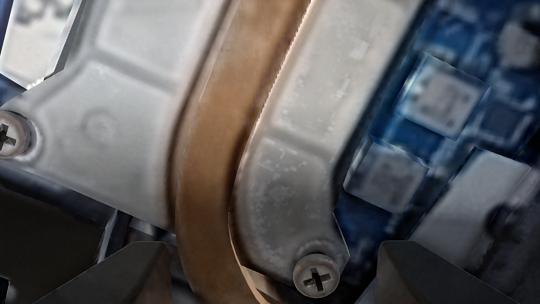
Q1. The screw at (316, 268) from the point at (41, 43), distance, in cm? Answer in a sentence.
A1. The screw at (316, 268) and the point at (41, 43) sit about 4.6 cm from each other.

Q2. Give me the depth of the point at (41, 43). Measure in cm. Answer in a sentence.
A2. The camera's distance to the point at (41, 43) comes out to 7.4 cm.

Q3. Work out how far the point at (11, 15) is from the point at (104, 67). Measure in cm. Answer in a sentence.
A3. The Euclidean distance from the point at (11, 15) to the point at (104, 67) measures 1.4 cm.

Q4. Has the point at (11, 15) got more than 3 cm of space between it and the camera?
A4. Yes.

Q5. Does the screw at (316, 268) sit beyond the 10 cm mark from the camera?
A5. No.

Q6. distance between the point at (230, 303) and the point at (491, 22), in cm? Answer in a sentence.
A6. In the real scene, the point at (230, 303) and the point at (491, 22) are separated by 5.3 cm, point to point.

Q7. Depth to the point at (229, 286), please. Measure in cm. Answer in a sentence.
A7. The camera sees the point at (229, 286) at a depth of 8.1 cm.

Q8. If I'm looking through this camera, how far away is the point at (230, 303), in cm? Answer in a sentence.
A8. The camera sees the point at (230, 303) at a depth of 8.2 cm.

